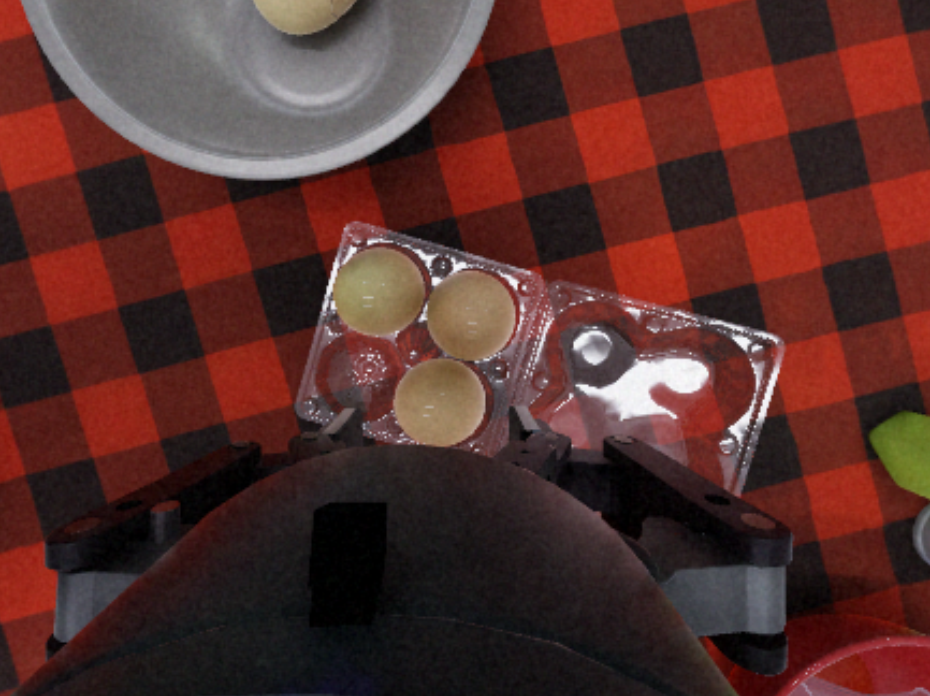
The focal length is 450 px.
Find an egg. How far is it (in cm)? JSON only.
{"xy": [422, 404], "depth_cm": 19.8}
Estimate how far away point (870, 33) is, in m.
0.260
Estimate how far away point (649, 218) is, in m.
0.261
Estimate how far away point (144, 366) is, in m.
0.259
